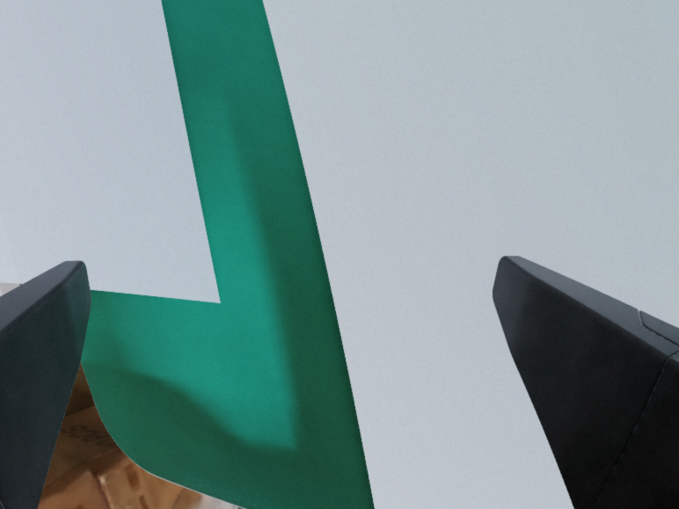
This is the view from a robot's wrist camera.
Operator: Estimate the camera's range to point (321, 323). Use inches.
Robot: That's 6.1 in.
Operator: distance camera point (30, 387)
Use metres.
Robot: Depth: 0.078 m.
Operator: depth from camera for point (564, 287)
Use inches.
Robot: Around 3.9 in.
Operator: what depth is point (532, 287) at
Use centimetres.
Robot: It's about 10.5 cm away.
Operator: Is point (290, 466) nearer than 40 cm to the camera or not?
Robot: Yes
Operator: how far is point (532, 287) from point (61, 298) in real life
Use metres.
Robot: That's roughly 0.086 m.
